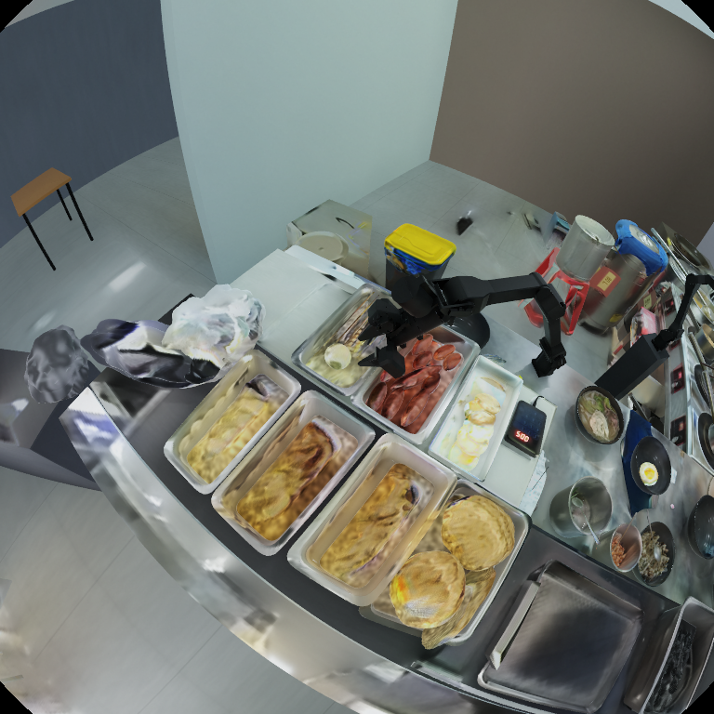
- what is distance of the spot at pixel (645, 453) to the camera
A rough figure will do. Use a full sentence.
- The estimated depth of the spot at pixel (645, 453) from the camera is 78 centimeters.
- I need to know which is nearer the camera, the yellow lid at (436, 247) or the fried patty at (480, 548). Use a full sentence.
- Of the yellow lid at (436, 247) and the fried patty at (480, 548), the camera is closer to the fried patty.
- Distance, the fried patty at (480, 548) to the yellow lid at (436, 247)? A rough figure will do. Use a full sentence.
- Measured point to point, the fried patty at (480, 548) and the yellow lid at (436, 247) are 166 centimeters apart.
- So how far away from us is the spot at pixel (362, 436) in this picture? A rough figure will do. Use a full sentence.
- The range from the camera to the spot at pixel (362, 436) is 67 centimeters.
- How far off is the spot at pixel (576, 598) from the spot at pixel (581, 231)? A rough figure will do. Use a full sentence.
- The spot at pixel (576, 598) lies at a distance from the spot at pixel (581, 231) of about 189 centimeters.
